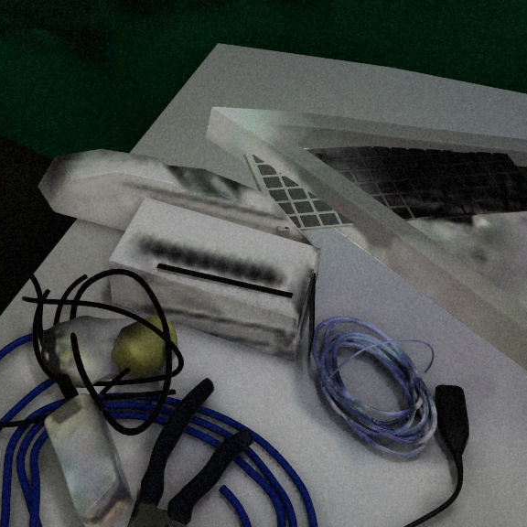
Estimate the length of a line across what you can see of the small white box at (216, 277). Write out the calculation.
Actual size ~ 18.2 cm
Edges: (116, 247), (314, 307)
Size in pixels = sqrt((314 - 116)**2 + (307 - 247)**2) = 207 px
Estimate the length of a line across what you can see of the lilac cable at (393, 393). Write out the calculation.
Actual size ~ 10.2 cm
Edges: (317, 367), (436, 408)
Size in pixels = sqrt((436 - 317)**2 + (408 - 367)**2) = 126 px
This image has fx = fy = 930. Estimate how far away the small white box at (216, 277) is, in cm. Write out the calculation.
Distance from the camera = focal length * actual size / size in pixels = 930 * 18.2 / 207 = 81.8 cm
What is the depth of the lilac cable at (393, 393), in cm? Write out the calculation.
Distance from the camera = focal length * actual size / size in pixels = 930 * 10.2 / 126 = 75.3 cm
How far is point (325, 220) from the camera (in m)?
0.869
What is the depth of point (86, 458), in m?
0.655
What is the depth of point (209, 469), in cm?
67.7
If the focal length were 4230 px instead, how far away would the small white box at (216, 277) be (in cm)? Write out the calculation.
Distance from the camera = focal length * actual size / size in pixels = 4230 * 18.2 / 207 = 371.9 cm
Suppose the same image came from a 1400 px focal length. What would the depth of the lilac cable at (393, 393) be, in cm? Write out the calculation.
Distance from the camera = focal length * actual size / size in pixels = 1400 * 10.2 / 126 = 113.3 cm
